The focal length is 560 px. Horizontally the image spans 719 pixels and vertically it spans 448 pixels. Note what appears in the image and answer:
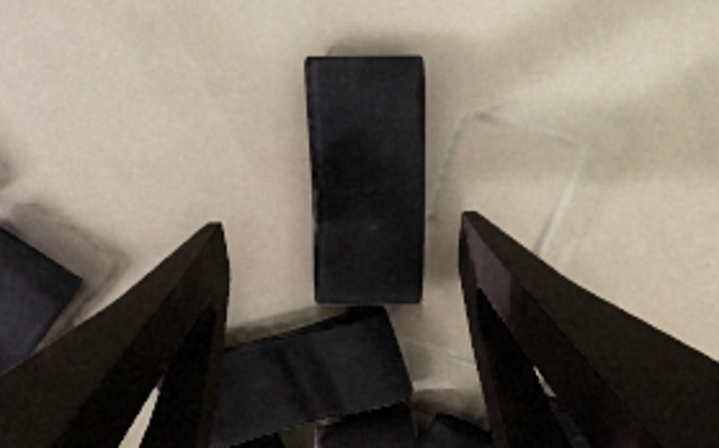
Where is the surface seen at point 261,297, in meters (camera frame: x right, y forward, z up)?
(-0.024, 0.139, -0.016)

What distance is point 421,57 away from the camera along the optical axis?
0.362ft

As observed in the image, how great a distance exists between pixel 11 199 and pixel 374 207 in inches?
3.25

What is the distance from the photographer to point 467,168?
4.98 inches

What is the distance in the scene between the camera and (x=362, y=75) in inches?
4.32

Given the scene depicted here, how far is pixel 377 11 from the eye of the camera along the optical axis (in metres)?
0.110

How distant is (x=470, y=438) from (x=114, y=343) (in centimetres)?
10.1

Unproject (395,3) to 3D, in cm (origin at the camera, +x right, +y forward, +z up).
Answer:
(0.8, 11.0, 4.6)

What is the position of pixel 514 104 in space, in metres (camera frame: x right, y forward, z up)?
(0.034, 0.120, 0.027)

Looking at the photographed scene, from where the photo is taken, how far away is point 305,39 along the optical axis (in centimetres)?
11.2

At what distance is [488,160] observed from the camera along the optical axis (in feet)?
0.413

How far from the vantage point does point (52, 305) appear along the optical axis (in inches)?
5.14

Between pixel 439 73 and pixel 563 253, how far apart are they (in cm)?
5.3

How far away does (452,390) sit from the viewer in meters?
0.153

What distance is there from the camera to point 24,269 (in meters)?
0.127
